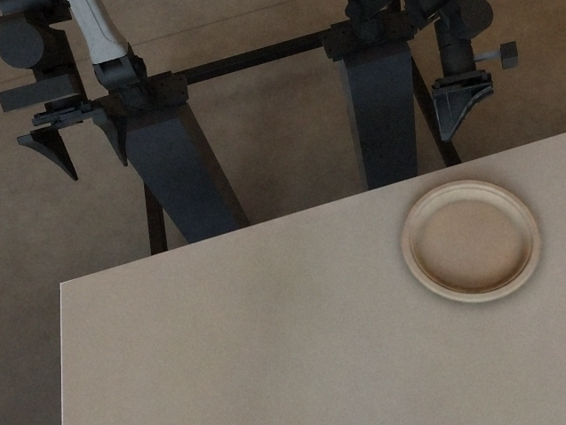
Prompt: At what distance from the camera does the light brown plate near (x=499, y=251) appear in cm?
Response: Maybe 100.7 centimetres.

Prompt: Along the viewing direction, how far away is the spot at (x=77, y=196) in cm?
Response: The spot at (x=77, y=196) sits about 224.6 centimetres away.

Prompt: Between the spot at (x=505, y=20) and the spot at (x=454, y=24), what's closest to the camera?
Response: The spot at (x=454, y=24), it seems.

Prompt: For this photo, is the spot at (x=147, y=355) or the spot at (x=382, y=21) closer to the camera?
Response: The spot at (x=147, y=355), I think.

